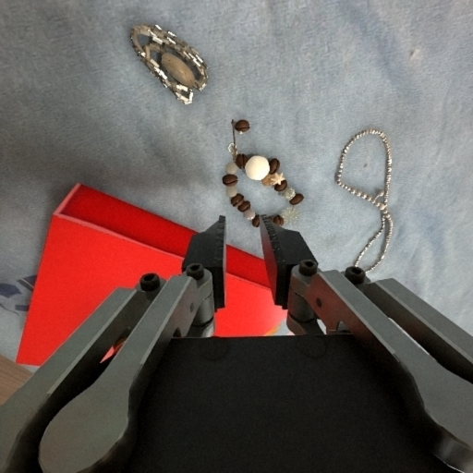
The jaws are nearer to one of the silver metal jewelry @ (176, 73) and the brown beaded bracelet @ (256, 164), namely the brown beaded bracelet.
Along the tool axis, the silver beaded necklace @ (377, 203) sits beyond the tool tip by 74 millimetres.
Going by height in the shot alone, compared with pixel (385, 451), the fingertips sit higher.
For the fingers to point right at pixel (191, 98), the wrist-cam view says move up.
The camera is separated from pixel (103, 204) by 168 millimetres.
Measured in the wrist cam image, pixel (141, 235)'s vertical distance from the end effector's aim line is 18 millimetres down.
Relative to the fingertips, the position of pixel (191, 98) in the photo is higher.
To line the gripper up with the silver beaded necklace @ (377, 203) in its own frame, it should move 123 millimetres right and 14 millimetres down.
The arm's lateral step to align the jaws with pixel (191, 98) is 29 millimetres left.
